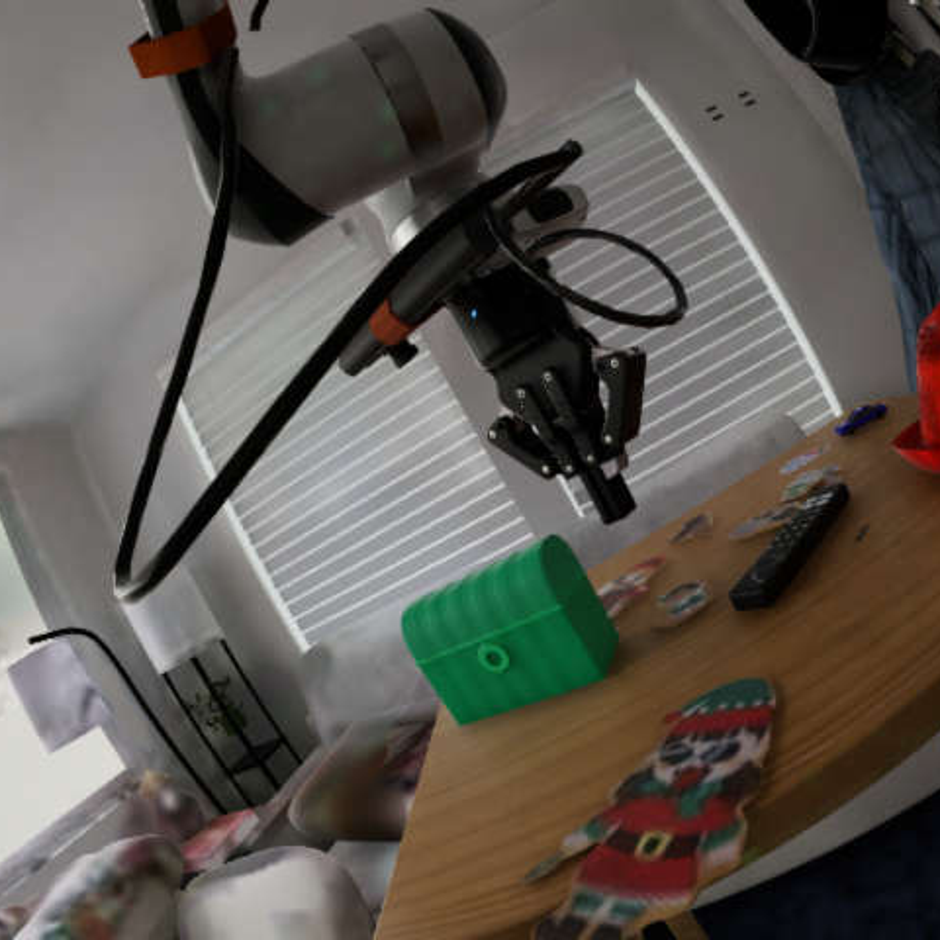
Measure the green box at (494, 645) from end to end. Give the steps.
True size ≈ 14.0 cm
Edge pixels: (426, 678), (597, 597)
Apparent size = √((597 - 426)² + (678 - 597)²) = 189 px
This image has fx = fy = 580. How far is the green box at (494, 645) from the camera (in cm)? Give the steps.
Depth = focal length · true size / apparent size = 580 · 14.0 / 189 = 43.0 cm
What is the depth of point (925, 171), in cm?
48.5
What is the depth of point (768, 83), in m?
1.461
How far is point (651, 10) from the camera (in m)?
1.487
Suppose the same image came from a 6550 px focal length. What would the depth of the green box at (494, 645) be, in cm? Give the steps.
Depth = focal length · true size / apparent size = 6550 · 14.0 / 189 = 485.2 cm
